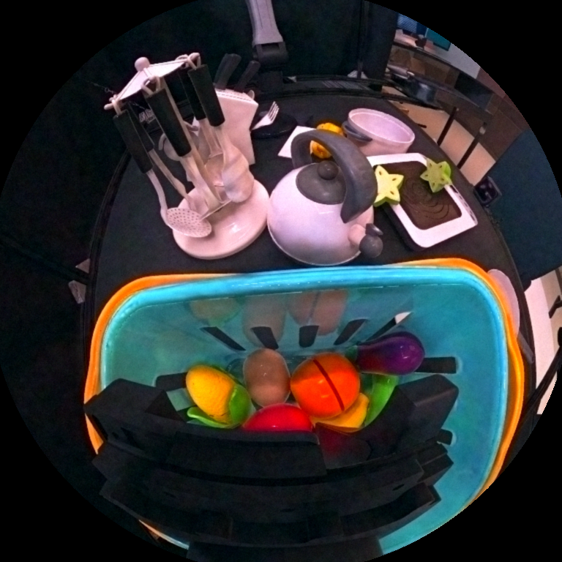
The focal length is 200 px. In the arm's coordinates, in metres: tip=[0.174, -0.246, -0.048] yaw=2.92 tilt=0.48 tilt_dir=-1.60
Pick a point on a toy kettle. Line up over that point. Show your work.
Toy kettle: at (354, 231)
Spot straight below the gripper: (279, 422)
Error right in the picture ≈ 0.069 m
Error up in the picture ≈ 0.160 m
Picture right, in the arm's axes = (cos(yaw), sin(yaw)) = (cos(2.92), sin(2.92)) = (-0.976, 0.220)
Picture up, in the arm's axes = (-sin(yaw), cos(yaw)) = (-0.220, -0.976)
Move = error right * picture right + error up * picture up = 0.069 * (-0.976, 0.220) + 0.160 * (-0.220, -0.976) = (-0.103, -0.141) m
New position = tip + move = (0.174, -0.246) + (-0.103, -0.141) = (0.071, -0.387) m
Length of the move = sqrt((-0.103)^2 + (-0.141)^2) = 0.175 m
Lined up to begin with (within 0.02 m)? 0.175 >= 0.02, so no
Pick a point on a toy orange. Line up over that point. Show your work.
Toy orange: at (309, 382)
Spot straight below the gripper: (279, 422)
Error right in the picture ≈ 0.023 m
Error up in the picture ≈ 0.038 m
Picture right, in the arm's axes = (cos(yaw), sin(yaw)) = (cos(2.92), sin(2.92)) = (-0.976, 0.220)
Picture up, in the arm's axes = (-sin(yaw), cos(yaw)) = (-0.220, -0.976)
Move = error right * picture right + error up * picture up = 0.023 * (-0.976, 0.220) + 0.038 * (-0.220, -0.976) = (-0.031, -0.032) m
New position = tip + move = (0.174, -0.246) + (-0.031, -0.032) = (0.143, -0.278) m
Length of the move = sqrt((-0.031)^2 + (-0.032)^2) = 0.045 m
Lined up to begin with (within 0.02 m)? 0.045 >= 0.02, so no
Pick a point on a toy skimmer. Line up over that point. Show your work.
Toy skimmer: at (179, 219)
Spot straight below the gripper: (279, 422)
Error right in the picture ≈ -0.112 m
Error up in the picture ≈ 0.197 m
Picture right, in the arm's axes = (cos(yaw), sin(yaw)) = (cos(2.92), sin(2.92)) = (-0.976, 0.220)
Picture up, in the arm's axes = (-sin(yaw), cos(yaw)) = (-0.220, -0.976)
Move = error right * picture right + error up * picture up = -0.112 * (-0.976, 0.220) + 0.197 * (-0.220, -0.976) = (0.066, -0.217) m
New position = tip + move = (0.174, -0.246) + (0.066, -0.217) = (0.240, -0.463) m
Length of the move = sqrt(0.066^2 + (-0.217)^2) = 0.227 m
Lined up to begin with (within 0.02 m)? 0.227 >= 0.02, so no
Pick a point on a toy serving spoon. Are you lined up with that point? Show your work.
Toy serving spoon: at (235, 163)
Spot straight below the gripper: (279, 422)
Error right in the picture ≈ -0.042 m
Error up in the picture ≈ 0.239 m
Picture right, in the arm's axes = (cos(yaw), sin(yaw)) = (cos(2.92), sin(2.92)) = (-0.976, 0.220)
Picture up, in the arm's axes = (-sin(yaw), cos(yaw)) = (-0.220, -0.976)
Move = error right * picture right + error up * picture up = -0.042 * (-0.976, 0.220) + 0.239 * (-0.220, -0.976) = (-0.012, -0.243) m
New position = tip + move = (0.174, -0.246) + (-0.012, -0.243) = (0.162, -0.489) m
Length of the move = sqrt((-0.012)^2 + (-0.243)^2) = 0.243 m
Lined up (within 0.02 m)? 0.243 >= 0.02, so no
